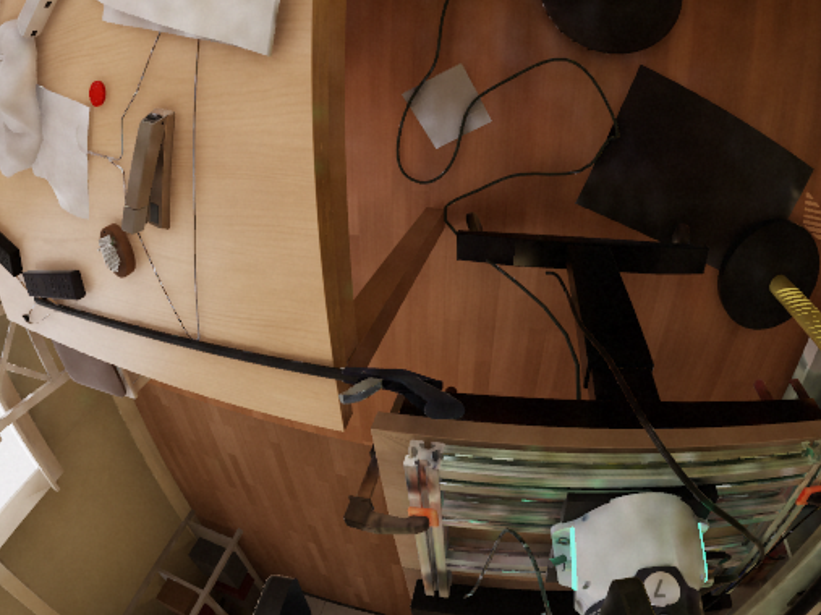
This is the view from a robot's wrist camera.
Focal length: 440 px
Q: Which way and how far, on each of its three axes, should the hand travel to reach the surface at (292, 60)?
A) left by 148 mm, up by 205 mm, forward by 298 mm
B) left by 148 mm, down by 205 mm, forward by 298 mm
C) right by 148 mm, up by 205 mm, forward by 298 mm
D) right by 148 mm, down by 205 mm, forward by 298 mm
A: A
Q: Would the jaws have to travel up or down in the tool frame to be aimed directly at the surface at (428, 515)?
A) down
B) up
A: A
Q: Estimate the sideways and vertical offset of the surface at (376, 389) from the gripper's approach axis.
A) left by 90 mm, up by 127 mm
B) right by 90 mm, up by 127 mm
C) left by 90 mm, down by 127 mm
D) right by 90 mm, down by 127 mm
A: C
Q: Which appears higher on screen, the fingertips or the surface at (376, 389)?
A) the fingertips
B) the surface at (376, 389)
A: B
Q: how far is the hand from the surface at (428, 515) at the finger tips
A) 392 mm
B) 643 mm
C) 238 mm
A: A
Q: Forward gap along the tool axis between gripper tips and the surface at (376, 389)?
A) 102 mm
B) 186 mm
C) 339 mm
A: C
